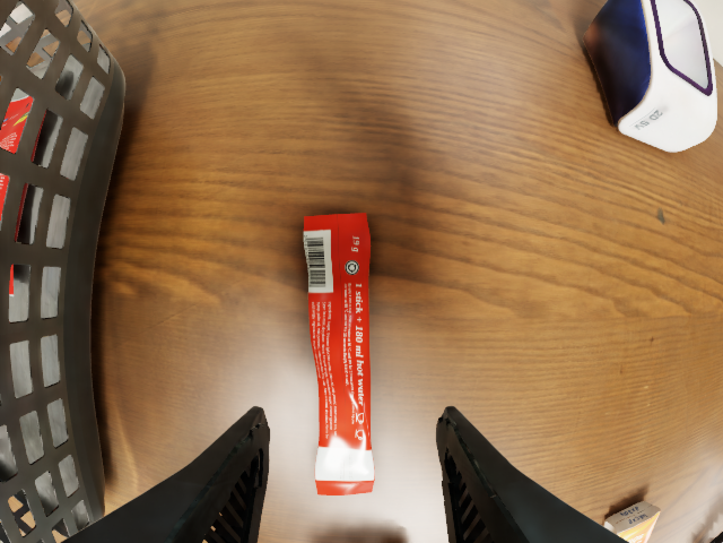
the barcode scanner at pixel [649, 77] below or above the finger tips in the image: Above.
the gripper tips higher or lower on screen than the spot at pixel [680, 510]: Higher.
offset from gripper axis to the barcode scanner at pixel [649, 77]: Right by 0.181 meters, then up by 0.142 meters.
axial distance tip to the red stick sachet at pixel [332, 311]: 0.071 meters.
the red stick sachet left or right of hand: Left.
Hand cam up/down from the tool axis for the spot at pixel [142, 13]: Up.
